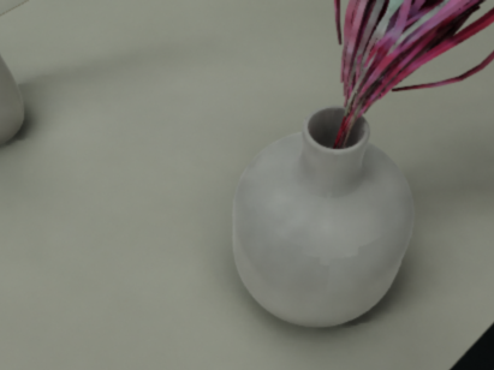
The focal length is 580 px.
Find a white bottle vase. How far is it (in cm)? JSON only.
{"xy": [355, 225], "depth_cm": 21.9}
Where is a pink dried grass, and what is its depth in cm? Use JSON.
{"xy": [372, 47], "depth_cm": 18.1}
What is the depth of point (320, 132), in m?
0.222
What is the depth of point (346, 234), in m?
0.219
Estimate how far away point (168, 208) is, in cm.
31.5
